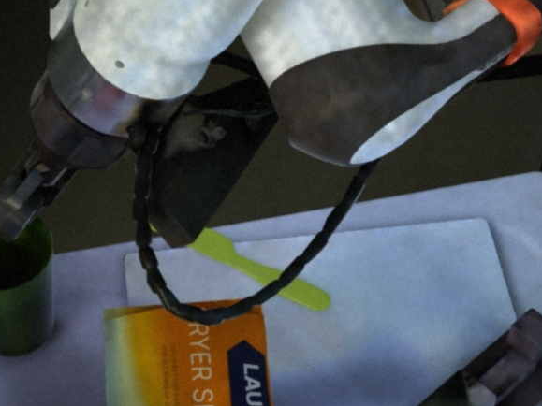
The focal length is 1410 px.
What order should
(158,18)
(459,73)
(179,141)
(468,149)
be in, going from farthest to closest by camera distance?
(468,149) > (179,141) > (459,73) > (158,18)

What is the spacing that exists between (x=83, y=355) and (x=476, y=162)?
1.442 m

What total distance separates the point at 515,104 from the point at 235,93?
65.25 inches

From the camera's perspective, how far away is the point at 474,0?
2.725ft

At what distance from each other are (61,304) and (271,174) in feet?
4.262

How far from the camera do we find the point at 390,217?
1.171m

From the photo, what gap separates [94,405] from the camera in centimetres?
105.3

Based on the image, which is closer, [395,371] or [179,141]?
[179,141]

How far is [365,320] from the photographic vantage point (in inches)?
43.29

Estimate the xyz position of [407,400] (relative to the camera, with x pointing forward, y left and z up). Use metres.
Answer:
(1.056, -0.103, -0.149)

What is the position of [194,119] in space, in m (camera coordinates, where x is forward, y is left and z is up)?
(0.896, 0.049, 0.053)

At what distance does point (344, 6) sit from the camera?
80.2 cm

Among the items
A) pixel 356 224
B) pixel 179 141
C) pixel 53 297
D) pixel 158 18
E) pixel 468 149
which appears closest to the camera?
pixel 158 18

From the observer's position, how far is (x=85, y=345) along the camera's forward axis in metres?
1.086

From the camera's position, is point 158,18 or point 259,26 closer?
point 158,18

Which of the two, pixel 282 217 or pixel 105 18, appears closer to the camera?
pixel 105 18

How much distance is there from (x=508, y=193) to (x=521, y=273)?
8.2cm

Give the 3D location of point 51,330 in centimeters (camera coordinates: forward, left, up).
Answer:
(108.7, 16.9, -9.9)

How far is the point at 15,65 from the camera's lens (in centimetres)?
253.5

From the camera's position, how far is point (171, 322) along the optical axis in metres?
0.919

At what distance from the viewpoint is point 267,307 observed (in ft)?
3.624

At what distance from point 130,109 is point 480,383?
14.43 inches

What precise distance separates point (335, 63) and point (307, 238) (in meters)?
0.370
